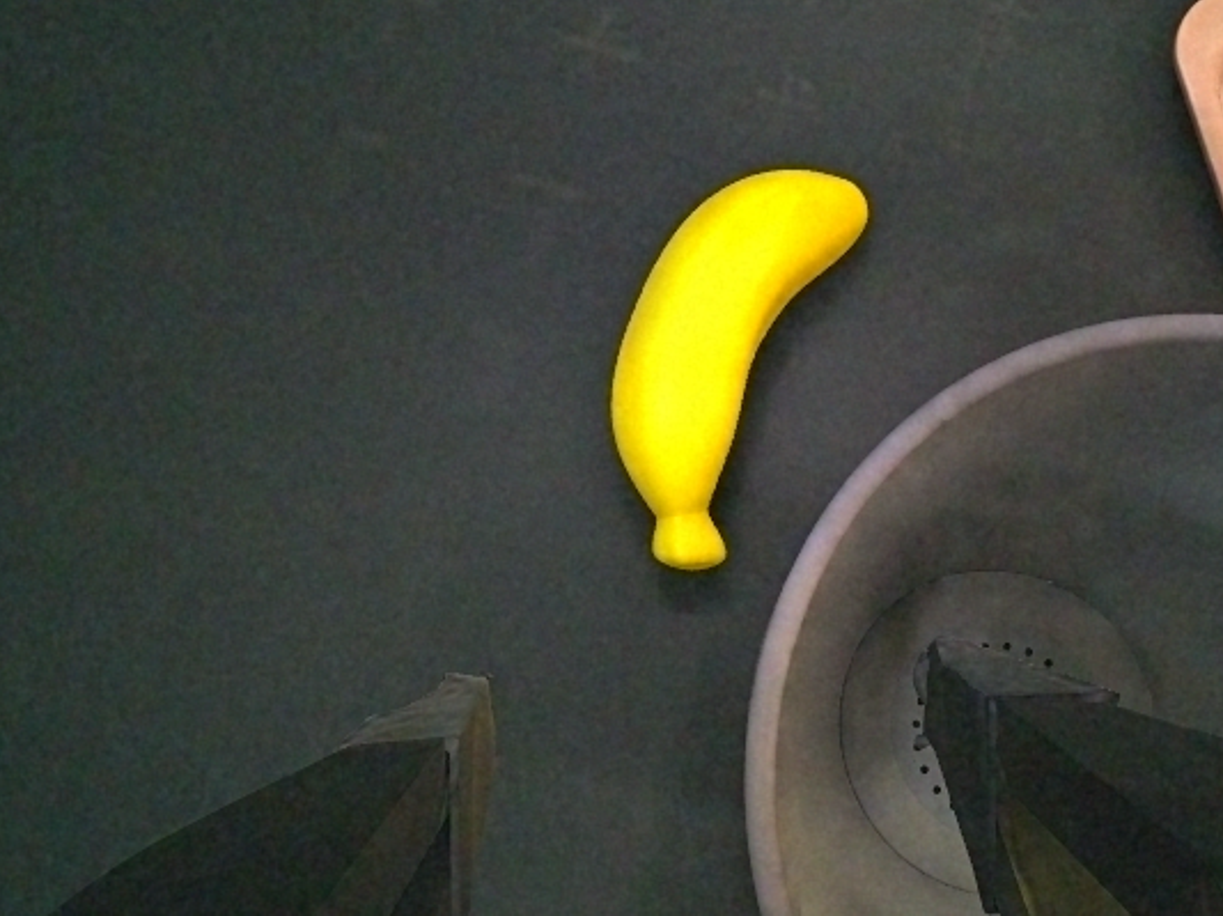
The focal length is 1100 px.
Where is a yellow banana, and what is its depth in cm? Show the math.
Pixel: (691, 299)
Opposite edges: (649, 505), (790, 170)
Size in pixels = sqrt((790 - 649)^2 + (505 - 170)^2) = 363 px
Physical size ≈ 7.9 cm
Distance = focal length * physical size / size in pixels = 1100 * 7.9 / 363 = 23.9 cm
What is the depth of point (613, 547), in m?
0.252
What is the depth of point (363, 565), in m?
0.249
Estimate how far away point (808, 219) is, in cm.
24.0
